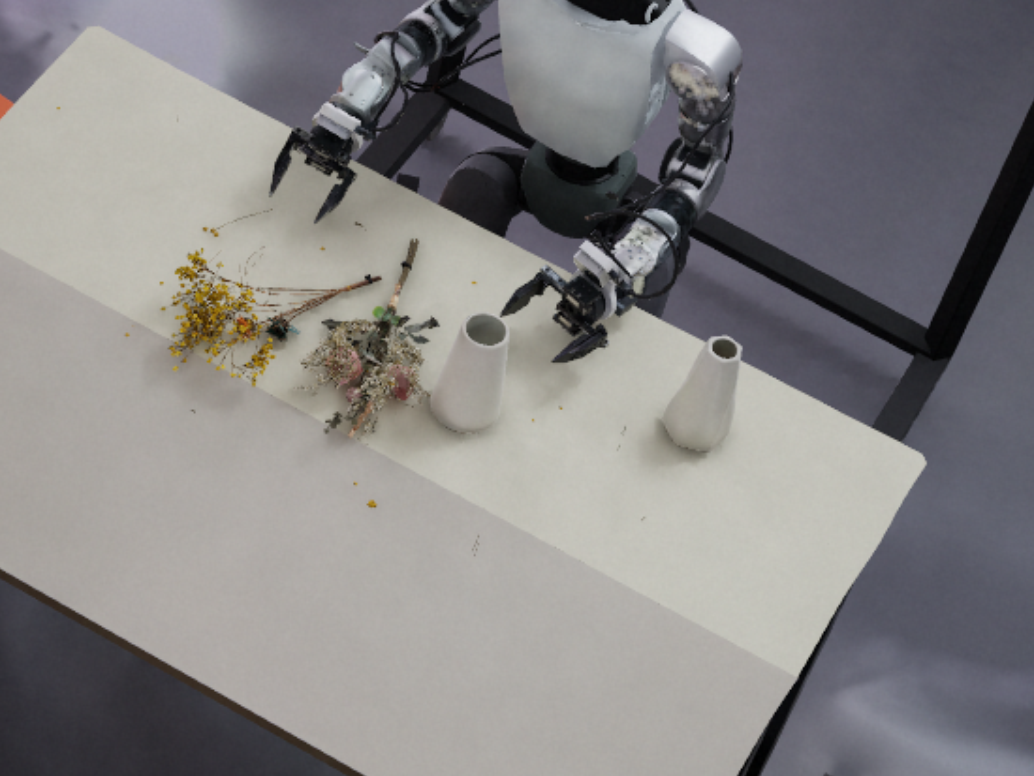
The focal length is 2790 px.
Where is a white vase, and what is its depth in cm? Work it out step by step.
Location: (472, 367)
Edges: (441, 368), (503, 377)
Span in the image = sqrt((503 - 441)^2 + (377 - 368)^2) = 63 px
True span: about 7.2 cm
Distance = focal length * true span / span in the image = 2790 * 7.2 / 63 = 318.9 cm
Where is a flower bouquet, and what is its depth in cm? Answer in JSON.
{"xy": [277, 327], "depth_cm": 325.6}
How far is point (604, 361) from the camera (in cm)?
333.7
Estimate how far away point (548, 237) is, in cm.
453.8
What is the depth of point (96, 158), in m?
3.40
